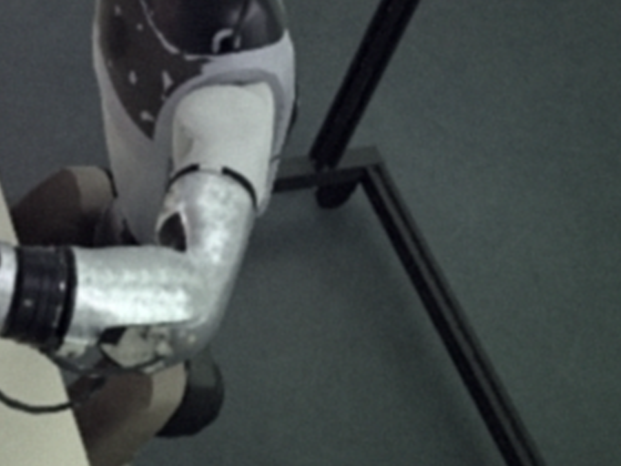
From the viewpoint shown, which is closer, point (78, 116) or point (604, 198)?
point (78, 116)

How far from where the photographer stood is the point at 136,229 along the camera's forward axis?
121.5 centimetres

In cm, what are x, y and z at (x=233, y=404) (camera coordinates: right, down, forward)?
(-12.2, 27.4, 211.2)

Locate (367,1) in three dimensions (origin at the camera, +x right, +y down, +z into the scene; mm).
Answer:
(122, -498, 2815)

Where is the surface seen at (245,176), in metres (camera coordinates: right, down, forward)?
(-0.047, -0.041, 0.940)

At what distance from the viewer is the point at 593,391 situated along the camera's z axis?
2356 millimetres

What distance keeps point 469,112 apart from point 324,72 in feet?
1.02

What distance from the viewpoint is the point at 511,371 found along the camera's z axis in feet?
7.63

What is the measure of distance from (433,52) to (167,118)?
181.6 centimetres

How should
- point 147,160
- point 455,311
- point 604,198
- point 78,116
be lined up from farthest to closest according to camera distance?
point 604,198 → point 78,116 → point 455,311 → point 147,160

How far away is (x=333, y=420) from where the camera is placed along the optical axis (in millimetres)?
2153

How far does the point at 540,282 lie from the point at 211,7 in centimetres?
156.3

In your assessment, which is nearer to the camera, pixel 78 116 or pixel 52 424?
pixel 52 424

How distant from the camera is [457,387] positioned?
227.1 centimetres

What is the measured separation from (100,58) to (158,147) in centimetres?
10.9

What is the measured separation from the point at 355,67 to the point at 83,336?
1.37 meters

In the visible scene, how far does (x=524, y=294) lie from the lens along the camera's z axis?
2.44 m

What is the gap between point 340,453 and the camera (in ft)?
6.96

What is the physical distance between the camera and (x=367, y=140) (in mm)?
2560

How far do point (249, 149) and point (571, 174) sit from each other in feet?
5.96

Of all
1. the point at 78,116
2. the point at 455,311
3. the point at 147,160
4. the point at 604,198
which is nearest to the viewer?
the point at 147,160

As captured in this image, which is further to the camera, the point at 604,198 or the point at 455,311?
the point at 604,198

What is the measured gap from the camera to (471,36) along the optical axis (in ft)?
9.34
